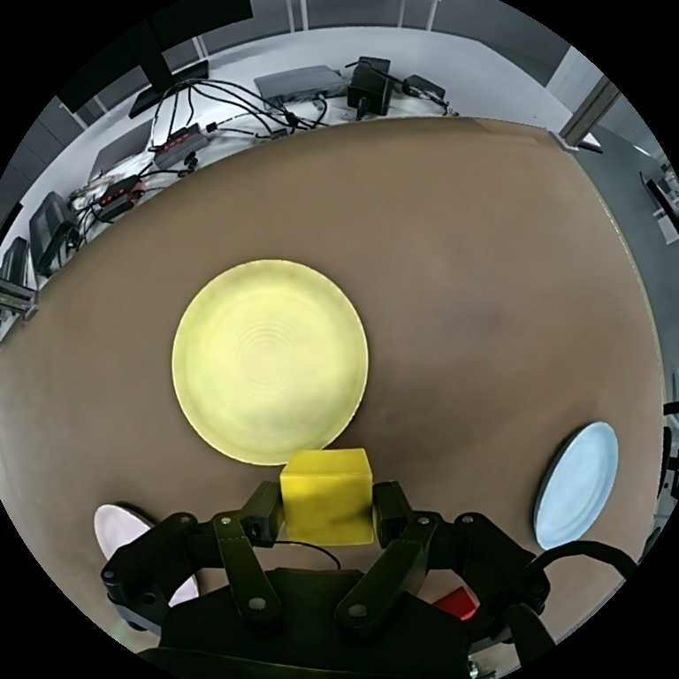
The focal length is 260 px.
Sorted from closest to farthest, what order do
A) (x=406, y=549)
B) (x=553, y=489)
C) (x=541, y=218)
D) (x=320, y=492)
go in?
(x=406, y=549) < (x=320, y=492) < (x=553, y=489) < (x=541, y=218)

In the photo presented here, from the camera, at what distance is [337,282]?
249 millimetres

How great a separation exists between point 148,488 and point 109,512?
10.9 centimetres

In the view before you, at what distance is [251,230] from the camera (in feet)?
0.85

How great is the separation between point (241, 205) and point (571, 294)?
0.45 metres

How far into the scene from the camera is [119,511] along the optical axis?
0.662 feet

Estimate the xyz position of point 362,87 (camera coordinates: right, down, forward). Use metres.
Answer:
(0.036, -0.398, 0.268)

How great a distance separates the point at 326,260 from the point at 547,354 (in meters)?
0.28

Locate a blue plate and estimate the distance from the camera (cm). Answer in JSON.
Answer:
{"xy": [587, 466], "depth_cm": 21.1}

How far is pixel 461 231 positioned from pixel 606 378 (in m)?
0.31

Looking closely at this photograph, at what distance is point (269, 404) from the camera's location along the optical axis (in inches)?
8.99

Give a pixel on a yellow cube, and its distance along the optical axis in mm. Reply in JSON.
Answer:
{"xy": [311, 503], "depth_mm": 119}

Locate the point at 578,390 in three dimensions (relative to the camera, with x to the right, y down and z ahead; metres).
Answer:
(0.312, 0.066, 0.230)

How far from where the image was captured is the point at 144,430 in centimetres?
22.6

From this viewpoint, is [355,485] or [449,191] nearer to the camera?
[355,485]

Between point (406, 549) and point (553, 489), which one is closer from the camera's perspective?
point (406, 549)

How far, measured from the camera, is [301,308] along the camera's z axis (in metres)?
0.24

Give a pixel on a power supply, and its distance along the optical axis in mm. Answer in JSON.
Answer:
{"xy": [62, 247], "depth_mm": 261}

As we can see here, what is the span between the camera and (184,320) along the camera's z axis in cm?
22.1

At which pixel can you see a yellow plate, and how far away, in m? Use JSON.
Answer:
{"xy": [253, 331], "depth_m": 0.239}

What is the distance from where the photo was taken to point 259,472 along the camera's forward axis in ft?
0.73
